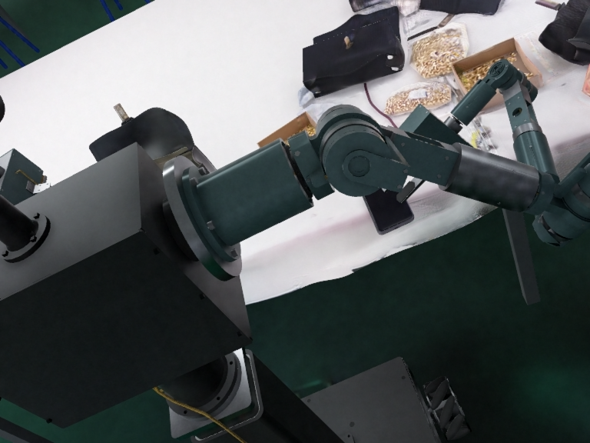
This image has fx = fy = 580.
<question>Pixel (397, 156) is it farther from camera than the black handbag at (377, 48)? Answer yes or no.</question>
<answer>no</answer>
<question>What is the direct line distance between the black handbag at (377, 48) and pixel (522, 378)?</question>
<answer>0.99 m</answer>
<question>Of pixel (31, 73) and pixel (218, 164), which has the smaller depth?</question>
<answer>pixel (218, 164)</answer>
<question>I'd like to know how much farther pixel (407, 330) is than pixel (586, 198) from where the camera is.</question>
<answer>1.12 m</answer>
